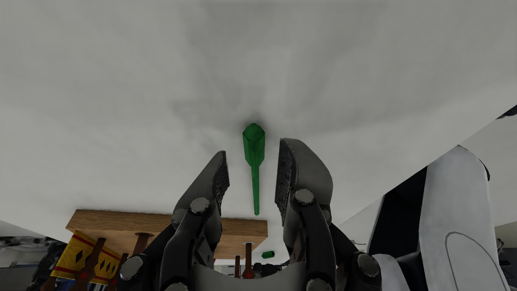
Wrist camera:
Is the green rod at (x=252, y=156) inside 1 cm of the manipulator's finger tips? Nope
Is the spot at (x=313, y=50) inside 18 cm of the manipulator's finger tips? Yep
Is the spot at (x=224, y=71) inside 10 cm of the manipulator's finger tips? Yep
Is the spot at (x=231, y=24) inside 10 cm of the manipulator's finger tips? Yep
